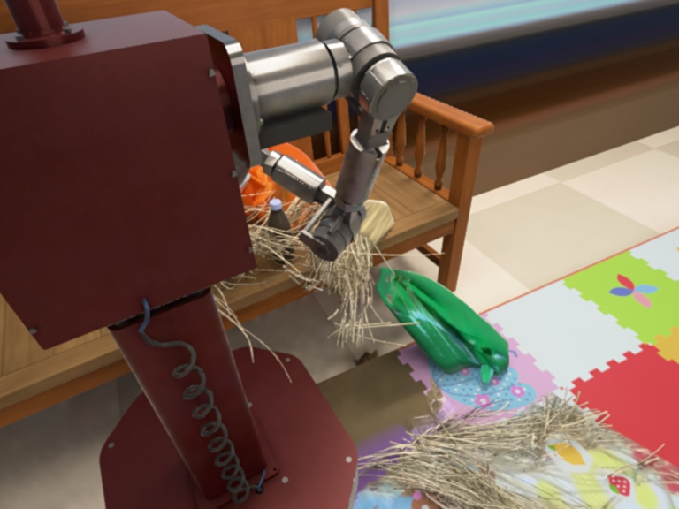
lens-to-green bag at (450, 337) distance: 139 cm
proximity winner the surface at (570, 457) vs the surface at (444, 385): The surface at (570, 457)
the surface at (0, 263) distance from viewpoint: 40 cm
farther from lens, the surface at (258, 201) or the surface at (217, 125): The surface at (258, 201)
